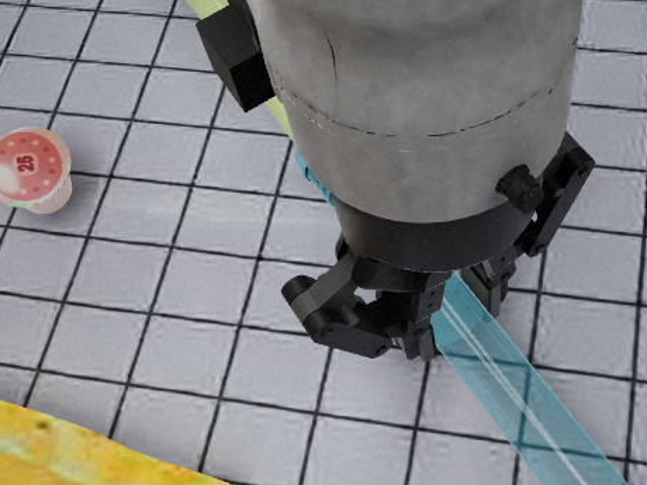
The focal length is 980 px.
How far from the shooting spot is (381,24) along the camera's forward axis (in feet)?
0.702

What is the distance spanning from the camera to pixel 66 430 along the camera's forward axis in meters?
0.459

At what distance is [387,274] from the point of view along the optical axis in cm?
36.1

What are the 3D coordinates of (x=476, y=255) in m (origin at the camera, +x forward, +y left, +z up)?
(0.325, -0.051, -0.004)

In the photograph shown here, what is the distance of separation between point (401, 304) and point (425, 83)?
0.175 meters

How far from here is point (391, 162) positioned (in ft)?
0.863

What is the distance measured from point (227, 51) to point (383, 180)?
0.092 m

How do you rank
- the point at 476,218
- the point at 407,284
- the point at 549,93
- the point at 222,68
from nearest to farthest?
the point at 549,93 → the point at 476,218 → the point at 222,68 → the point at 407,284

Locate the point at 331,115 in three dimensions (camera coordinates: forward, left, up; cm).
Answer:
(25.5, -0.2, 3.3)

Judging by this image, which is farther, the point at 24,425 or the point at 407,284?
the point at 24,425

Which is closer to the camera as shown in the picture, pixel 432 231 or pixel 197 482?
pixel 432 231

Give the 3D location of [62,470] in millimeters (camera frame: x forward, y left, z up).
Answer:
(450, 118, -103)

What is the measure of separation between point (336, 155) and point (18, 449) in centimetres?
26.2

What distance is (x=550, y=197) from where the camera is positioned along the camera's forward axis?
1.296 ft

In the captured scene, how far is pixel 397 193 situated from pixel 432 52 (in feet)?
0.191

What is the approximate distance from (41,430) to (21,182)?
13.4 cm

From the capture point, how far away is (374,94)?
24.2cm

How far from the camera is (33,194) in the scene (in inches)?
20.17

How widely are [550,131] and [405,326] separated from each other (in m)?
0.150

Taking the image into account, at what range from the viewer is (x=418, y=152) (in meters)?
0.257

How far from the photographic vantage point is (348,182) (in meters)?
0.283

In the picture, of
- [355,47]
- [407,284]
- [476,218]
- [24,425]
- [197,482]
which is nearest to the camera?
[355,47]

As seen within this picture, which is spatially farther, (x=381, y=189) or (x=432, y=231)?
(x=432, y=231)
